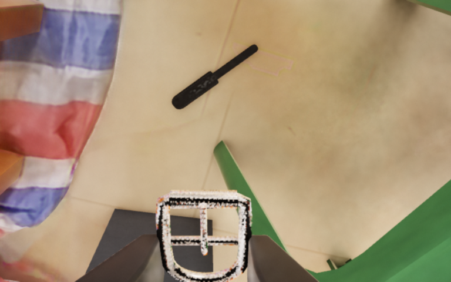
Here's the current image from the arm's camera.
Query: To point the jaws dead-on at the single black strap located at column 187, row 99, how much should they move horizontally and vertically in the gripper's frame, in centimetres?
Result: Left 4.4 centimetres, down 2.6 centimetres
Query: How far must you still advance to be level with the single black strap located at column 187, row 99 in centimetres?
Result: Approximately 36.7 centimetres
